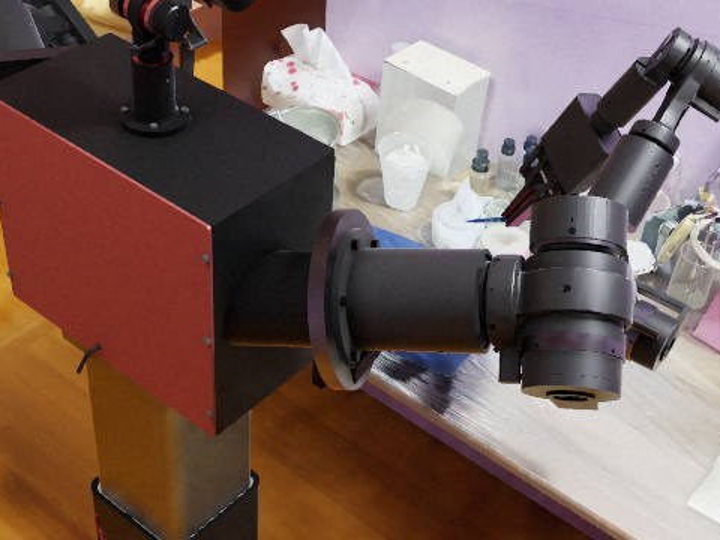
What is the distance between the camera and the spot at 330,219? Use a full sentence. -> The z-distance from the camera to the spot at 330,219 is 1018 mm.
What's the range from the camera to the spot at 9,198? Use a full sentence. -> Looking through the camera, the spot at 9,198 is about 1176 mm away.
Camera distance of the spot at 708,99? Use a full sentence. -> Along the camera's viewing axis, the spot at 708,99 is 1363 mm out.
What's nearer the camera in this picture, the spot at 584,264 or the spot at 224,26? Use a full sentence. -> Depth-wise, of the spot at 584,264 and the spot at 224,26, the nearer is the spot at 584,264.
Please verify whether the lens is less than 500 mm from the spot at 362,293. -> No.
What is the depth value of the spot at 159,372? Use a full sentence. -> In this image, the depth of the spot at 159,372 is roughly 1146 mm.
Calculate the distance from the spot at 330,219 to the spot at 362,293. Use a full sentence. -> Taking depth into account, the spot at 330,219 and the spot at 362,293 are 72 mm apart.
